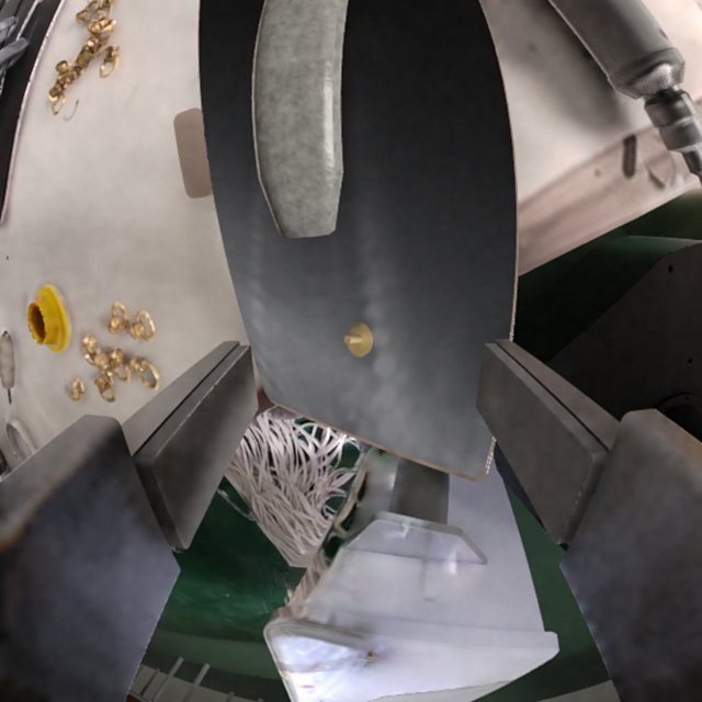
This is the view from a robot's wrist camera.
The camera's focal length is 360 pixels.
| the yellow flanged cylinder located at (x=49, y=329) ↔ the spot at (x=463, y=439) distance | 0.28 m |
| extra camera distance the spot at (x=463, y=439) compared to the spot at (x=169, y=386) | 0.06 m |
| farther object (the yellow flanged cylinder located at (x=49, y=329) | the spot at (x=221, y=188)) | The yellow flanged cylinder located at (x=49, y=329) |
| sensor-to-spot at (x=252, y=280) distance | 0.14 m |
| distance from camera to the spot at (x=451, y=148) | 0.10 m |
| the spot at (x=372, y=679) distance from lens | 0.43 m |
